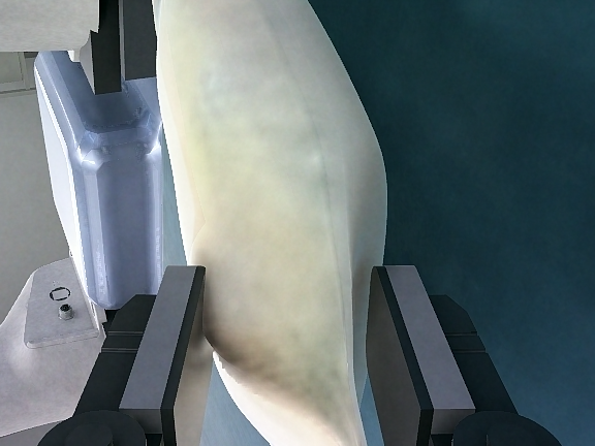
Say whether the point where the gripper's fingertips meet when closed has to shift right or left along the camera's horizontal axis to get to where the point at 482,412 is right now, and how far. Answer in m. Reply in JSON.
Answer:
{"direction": "right", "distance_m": 0.023}

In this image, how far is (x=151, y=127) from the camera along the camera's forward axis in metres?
0.55

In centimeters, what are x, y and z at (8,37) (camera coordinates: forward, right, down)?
(40.7, -18.5, -11.9)

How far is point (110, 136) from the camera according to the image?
53.9 cm

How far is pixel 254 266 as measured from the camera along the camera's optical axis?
0.10 m

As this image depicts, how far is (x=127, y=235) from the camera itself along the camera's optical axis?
23.67 inches

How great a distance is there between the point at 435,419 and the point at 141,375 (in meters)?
0.04

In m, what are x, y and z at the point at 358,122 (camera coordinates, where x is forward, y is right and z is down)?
(0.108, 0.010, -0.017)

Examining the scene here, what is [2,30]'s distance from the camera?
0.40 metres

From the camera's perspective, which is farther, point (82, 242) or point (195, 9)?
point (82, 242)

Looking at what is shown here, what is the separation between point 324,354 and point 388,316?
1.6 centimetres

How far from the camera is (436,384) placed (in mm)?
82

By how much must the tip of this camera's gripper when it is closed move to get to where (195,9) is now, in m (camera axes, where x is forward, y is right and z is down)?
(0.015, -0.019, -0.060)

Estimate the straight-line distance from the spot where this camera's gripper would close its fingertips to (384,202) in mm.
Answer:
28

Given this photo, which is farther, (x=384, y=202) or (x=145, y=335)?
(x=384, y=202)

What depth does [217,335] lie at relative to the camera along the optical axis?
0.10 metres

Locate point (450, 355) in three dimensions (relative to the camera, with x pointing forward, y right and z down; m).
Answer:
(0.087, 0.021, 0.018)

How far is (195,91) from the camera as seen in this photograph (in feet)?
0.39

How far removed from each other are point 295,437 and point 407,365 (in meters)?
0.04

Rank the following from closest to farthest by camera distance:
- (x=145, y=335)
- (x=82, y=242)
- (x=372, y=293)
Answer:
(x=145, y=335)
(x=372, y=293)
(x=82, y=242)

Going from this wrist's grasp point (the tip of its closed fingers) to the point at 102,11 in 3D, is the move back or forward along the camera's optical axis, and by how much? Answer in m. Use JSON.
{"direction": "forward", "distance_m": 0.290}

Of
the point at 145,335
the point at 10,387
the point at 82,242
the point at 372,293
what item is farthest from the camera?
the point at 10,387

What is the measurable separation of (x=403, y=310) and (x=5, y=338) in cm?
69.7

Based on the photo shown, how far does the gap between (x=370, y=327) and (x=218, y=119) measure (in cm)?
4.5

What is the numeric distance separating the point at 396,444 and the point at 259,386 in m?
0.02

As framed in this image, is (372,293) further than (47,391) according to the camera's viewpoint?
No

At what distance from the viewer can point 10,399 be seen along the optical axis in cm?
67.0
